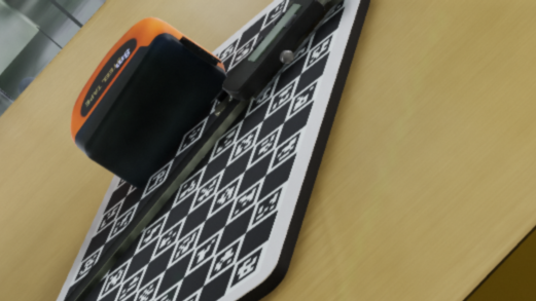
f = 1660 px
<question>need width of the tape measure
Measure in centimeters. Return JSON.</question>
<answer>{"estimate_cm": 8.0}</answer>
<question>What is the distance between the callipers seen at (264, 73) and the tape measure seen at (150, 105), measured point to point (centimeters)? Return JSON.</question>
<answer>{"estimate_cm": 8.0}</answer>
